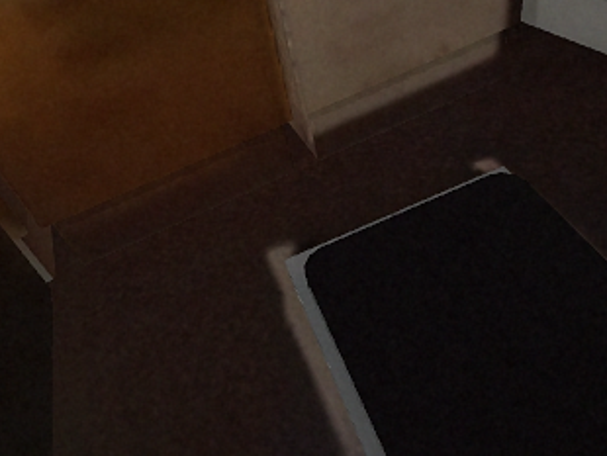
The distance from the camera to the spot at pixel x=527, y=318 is 0.146m.
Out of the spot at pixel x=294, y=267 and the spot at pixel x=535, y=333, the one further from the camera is the spot at pixel x=294, y=267.
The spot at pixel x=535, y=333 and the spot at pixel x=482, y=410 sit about 0.025m from each other.
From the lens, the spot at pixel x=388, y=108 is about 0.213m away.
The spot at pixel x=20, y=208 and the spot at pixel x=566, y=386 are 0.169m apart.
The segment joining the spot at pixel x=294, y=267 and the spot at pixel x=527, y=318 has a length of 0.068m.
